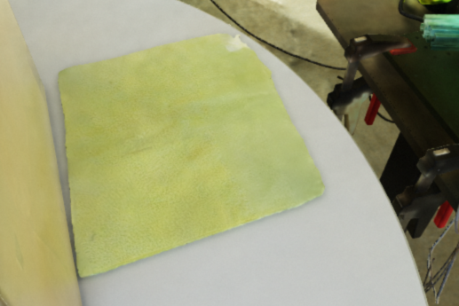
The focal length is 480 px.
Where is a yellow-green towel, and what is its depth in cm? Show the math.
Pixel: (211, 119)
Edge pixels: (68, 176), (283, 102)
Apparent size = √((283 - 68)² + (176 - 102)²) = 227 px
True size ≈ 32.0 cm
Depth = focal length × true size / apparent size = 480 × 32.0 / 227 = 67.7 cm
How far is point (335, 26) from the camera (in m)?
0.815
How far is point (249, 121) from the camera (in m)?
0.693
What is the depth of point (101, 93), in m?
0.727
